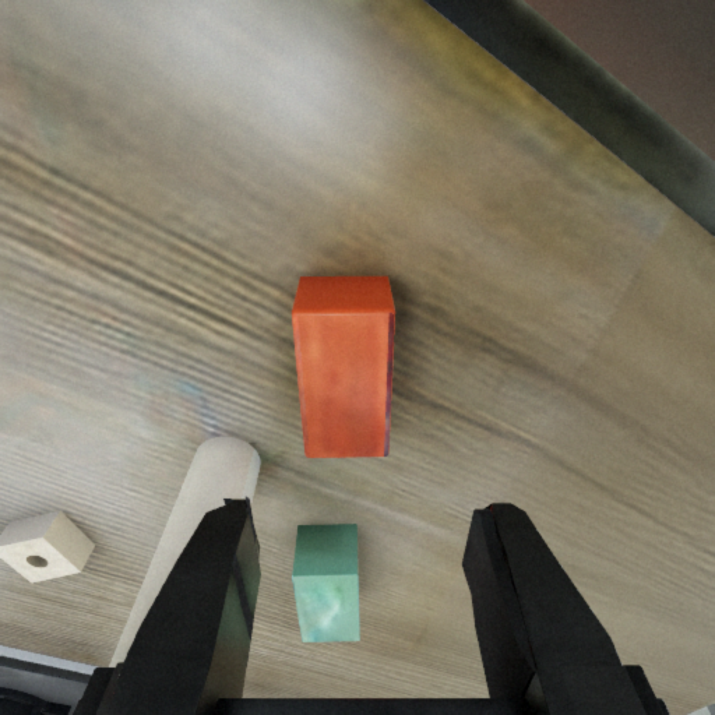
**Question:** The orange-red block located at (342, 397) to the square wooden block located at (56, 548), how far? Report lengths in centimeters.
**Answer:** 16.9 cm

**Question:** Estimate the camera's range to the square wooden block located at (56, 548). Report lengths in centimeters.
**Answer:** 21.0 cm

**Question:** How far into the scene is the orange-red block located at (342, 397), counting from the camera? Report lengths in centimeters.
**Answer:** 14.7 cm

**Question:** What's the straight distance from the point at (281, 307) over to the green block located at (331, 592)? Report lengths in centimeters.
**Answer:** 13.8 cm

